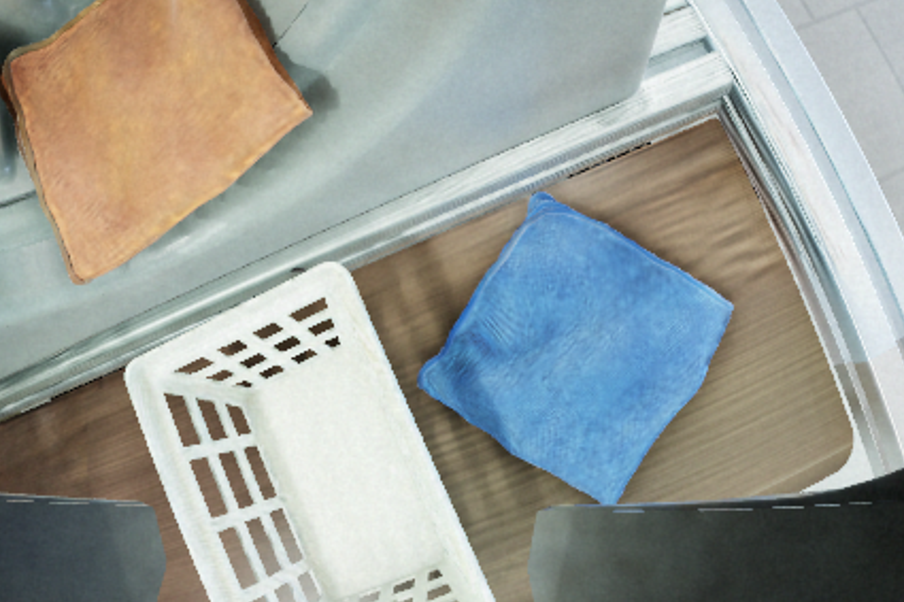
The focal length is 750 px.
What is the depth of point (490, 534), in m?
0.306
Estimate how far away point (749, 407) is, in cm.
29.1
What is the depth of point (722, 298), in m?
0.291
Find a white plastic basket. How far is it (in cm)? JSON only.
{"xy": [347, 437], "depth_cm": 32.4}
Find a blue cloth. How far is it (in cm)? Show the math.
Location: (577, 345)
Edge pixels: (511, 452), (643, 249)
Size in the image = √((643 − 511)² + (452 − 249)²) = 242 px
Real size ≈ 10.2 cm
Depth = focal length × real size / size in the image = 750 × 10.2 / 242 = 31.6 cm
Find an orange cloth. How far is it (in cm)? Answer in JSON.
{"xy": [177, 30], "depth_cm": 23.3}
